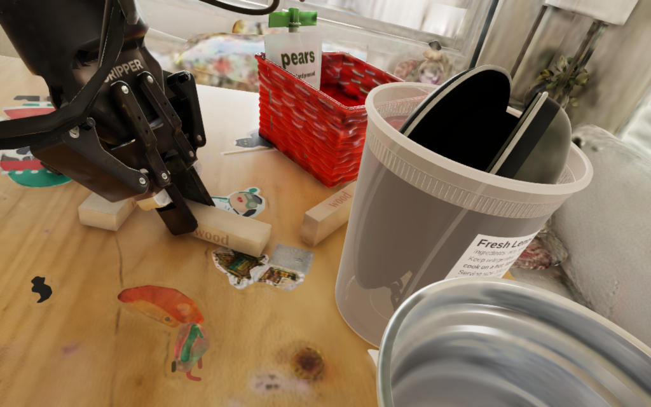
I need to know if the wooden block near (x=240, y=238) is closer than 20 centimeters to the camera.
=> no
How much distance separates the camera from the plush toy near (x=427, y=71)?
=> 162.3 centimeters
Given the spot at pixel (x=466, y=372) and the spot at pixel (x=196, y=247), return the one farther from the camera.
=> the spot at pixel (x=196, y=247)
depth from camera for the spot at pixel (x=599, y=341)
=> 13.6 centimeters
Determine whether the spot at pixel (x=185, y=335) is positioned farther from the camera than the spot at pixel (x=42, y=137).
=> yes
What's the camera depth reading for the spot at pixel (x=157, y=262)?
=> 27.7 centimeters
I'd like the distance from the camera to the spot at pixel (x=421, y=328).
=> 13.5 centimeters
